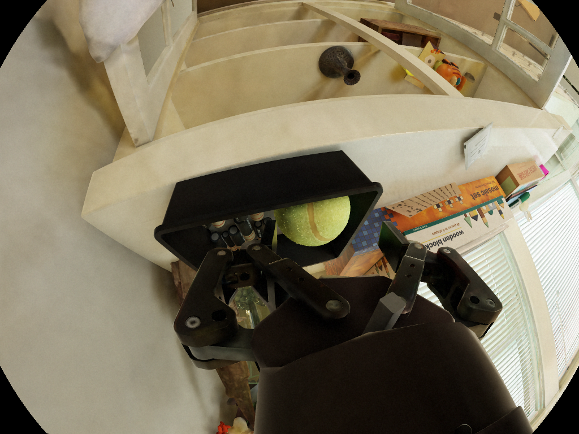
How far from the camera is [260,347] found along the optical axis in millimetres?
65

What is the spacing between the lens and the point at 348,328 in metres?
0.070

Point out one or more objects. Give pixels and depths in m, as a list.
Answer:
- dark stand (338, 63): 0.430 m

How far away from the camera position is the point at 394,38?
0.546 m

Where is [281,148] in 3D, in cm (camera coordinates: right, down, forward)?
(-0.6, -5.5, 17.5)

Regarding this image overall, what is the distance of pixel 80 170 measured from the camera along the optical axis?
163 mm

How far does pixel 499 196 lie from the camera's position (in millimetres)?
298

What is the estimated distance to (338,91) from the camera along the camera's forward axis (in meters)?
0.539

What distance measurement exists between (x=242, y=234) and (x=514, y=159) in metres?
0.555

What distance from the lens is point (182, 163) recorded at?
0.176 m

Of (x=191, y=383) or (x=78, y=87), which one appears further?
(x=191, y=383)

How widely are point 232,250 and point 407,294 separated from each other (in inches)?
9.44

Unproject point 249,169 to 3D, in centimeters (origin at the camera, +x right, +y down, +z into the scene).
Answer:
(-3.1, -3.6, 16.9)

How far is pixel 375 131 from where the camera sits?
0.596 feet

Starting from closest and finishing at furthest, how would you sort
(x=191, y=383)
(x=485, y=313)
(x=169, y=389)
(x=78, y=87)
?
(x=485, y=313) → (x=78, y=87) → (x=169, y=389) → (x=191, y=383)

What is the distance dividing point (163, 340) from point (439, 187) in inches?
18.78

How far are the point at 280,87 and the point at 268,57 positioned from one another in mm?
91

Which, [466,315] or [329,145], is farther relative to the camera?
[329,145]
